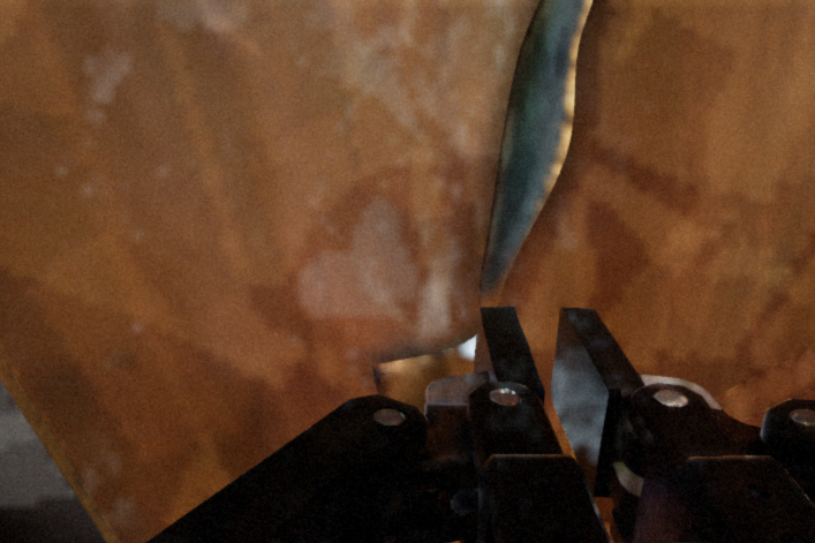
**Question:** How distant is the surface at (703, 165) from the gripper fingertips? Tell me briefly.
**Answer:** roughly 14.7 cm

**Question:** Is the target, the surface at (299, 132), left or right of where the fingers are? Answer in a sentence.
**Answer:** I'd say left.

**Question:** Are the gripper fingertips closer than 8 cm to the surface at (291, 374)? Yes or no?
**Answer:** no

**Question:** wrist cam: the surface at (299, 132) above or below the jaws' center line, how far
Tell me briefly.
**Answer:** Around 2.5 cm up, I think.

